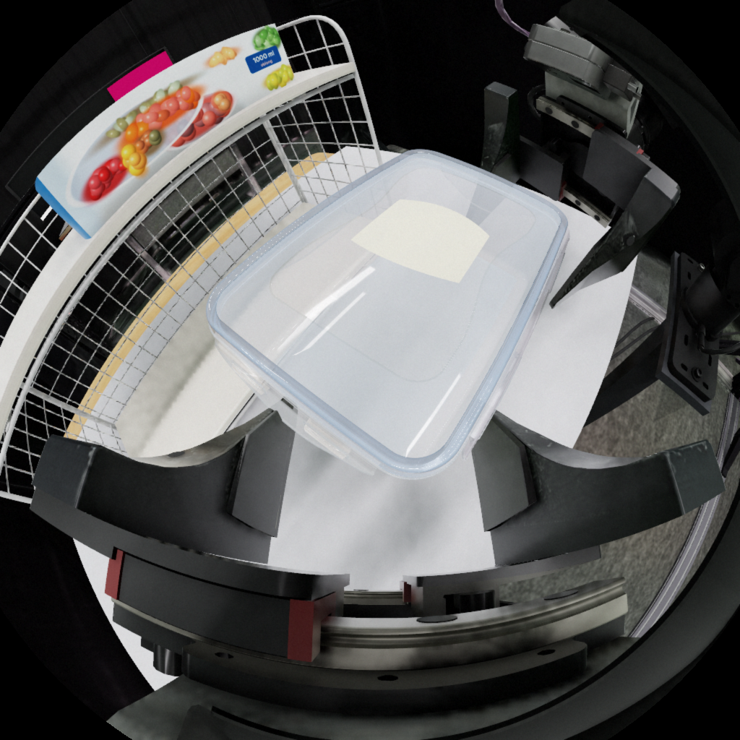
(1) am i right that the card sleeve seen at column 134, row 143 is further from camera than the point at column 417, row 110
True or false?
Solution: false
(2) is the point at column 461, row 97 nearer to camera compared to the shelf board seen at column 62, row 285
True or false?
Solution: false
(3) In the actual world, the card sleeve seen at column 134, row 143 is how far from the shelf board seen at column 62, row 285? Use a full sentence.
Solution: The shelf board seen at column 62, row 285 lies at a distance from the card sleeve seen at column 134, row 143 of about 8.1cm.
(4) From where this photo was taken, how far away is the point at column 261, row 481? Use a full sentence.
Solution: The range from the camera to the point at column 261, row 481 is 10.3cm.
(5) Which of the two, the point at column 272, row 92 or the point at column 698, row 273, is further from the camera? Use a full sentence.
Solution: When the point at column 272, row 92 and the point at column 698, row 273 are compared by camera distance, the farther is the point at column 698, row 273.
(6) Tell me the distance from the viewpoint to the point at column 676, row 315. Use a full sentence.
Solution: The depth of the point at column 676, row 315 is 20.2cm.
